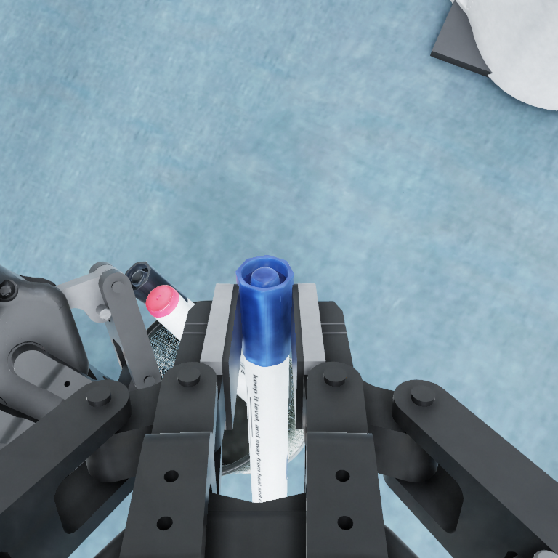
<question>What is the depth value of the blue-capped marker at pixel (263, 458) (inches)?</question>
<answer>8.1 inches or so.</answer>
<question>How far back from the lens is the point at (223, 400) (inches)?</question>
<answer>That's 5.3 inches.</answer>
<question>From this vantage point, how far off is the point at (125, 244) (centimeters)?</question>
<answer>The depth is 46.3 centimeters.</answer>
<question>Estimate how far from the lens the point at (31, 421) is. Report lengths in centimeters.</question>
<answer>Around 23.1 centimeters.</answer>
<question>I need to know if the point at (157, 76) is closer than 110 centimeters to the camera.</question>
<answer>Yes</answer>
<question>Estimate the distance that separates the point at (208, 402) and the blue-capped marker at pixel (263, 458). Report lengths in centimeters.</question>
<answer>~9.6 centimeters</answer>
